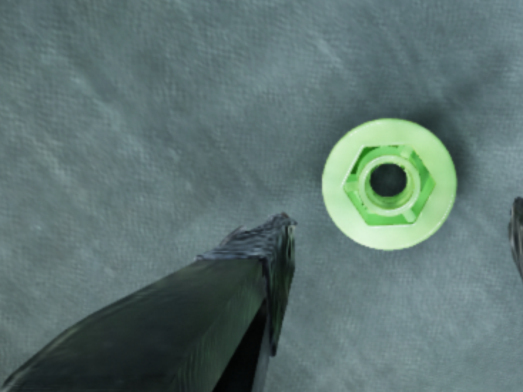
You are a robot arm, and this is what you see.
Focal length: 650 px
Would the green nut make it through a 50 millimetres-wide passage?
yes

